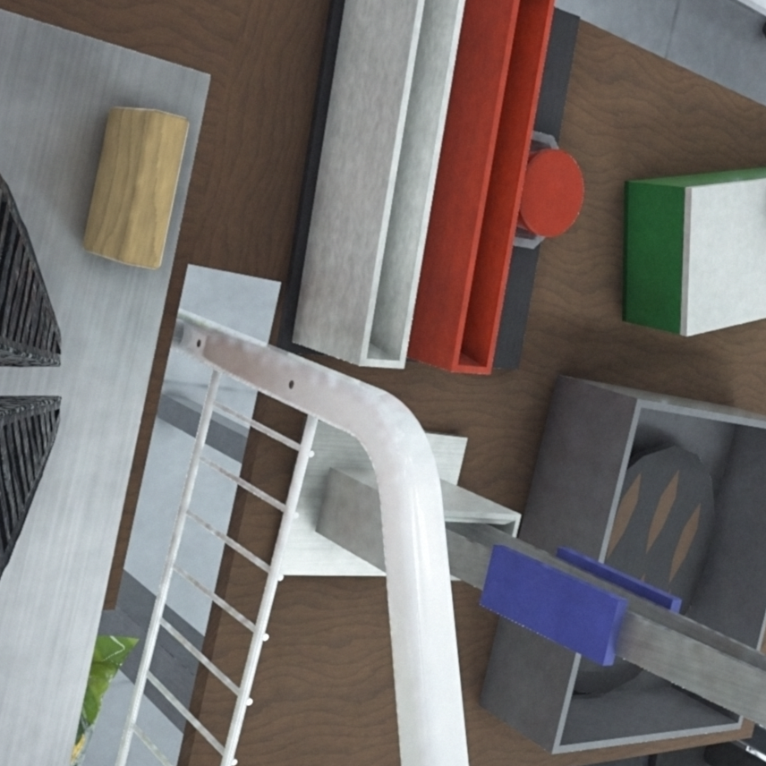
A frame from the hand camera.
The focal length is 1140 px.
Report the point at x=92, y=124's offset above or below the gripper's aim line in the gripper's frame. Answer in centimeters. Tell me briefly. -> Shift 5.2 cm up.
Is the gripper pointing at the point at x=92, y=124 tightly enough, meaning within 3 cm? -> Nope
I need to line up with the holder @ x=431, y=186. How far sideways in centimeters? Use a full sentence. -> Lining my fingers up with the holder @ x=431, y=186 takes a sideways move of 4.0 cm to the right.
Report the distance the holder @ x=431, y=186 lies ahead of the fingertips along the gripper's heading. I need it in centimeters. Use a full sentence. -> The along-axis distance from the fingertips to the holder @ x=431, y=186 works out to 25.2 cm.
